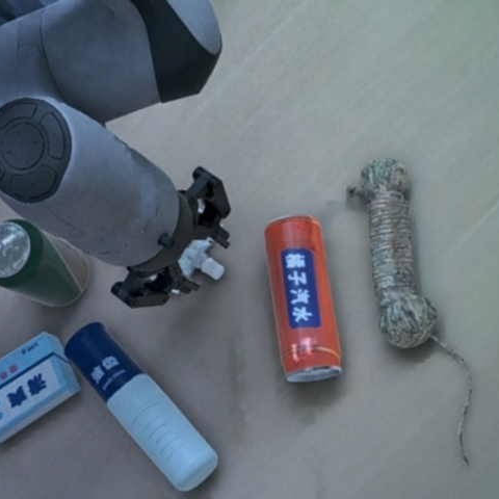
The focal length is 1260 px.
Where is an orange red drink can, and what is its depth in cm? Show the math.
Location: (313, 361)
Edge pixels: (289, 215), (314, 380)
Size in the image = sqrt((314 - 289)^2 + (380 - 215)^2) = 167 px
True size: about 15.0 cm
Distance from the camera = focal length * true size / size in the image = 1260 * 15.0 / 167 = 113.2 cm
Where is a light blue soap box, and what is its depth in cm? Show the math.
Location: (0, 390)
Edge pixels: (2, 357), (39, 416)
Size in the image = sqrt((39 - 2)^2 + (416 - 357)^2) = 70 px
True size: about 6.8 cm
Distance from the camera = focal length * true size / size in the image = 1260 * 6.8 / 70 = 122.4 cm
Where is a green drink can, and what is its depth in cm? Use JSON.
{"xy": [48, 277], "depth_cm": 117.3}
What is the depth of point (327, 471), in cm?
111.4
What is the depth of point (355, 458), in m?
1.11
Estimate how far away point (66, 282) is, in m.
1.20
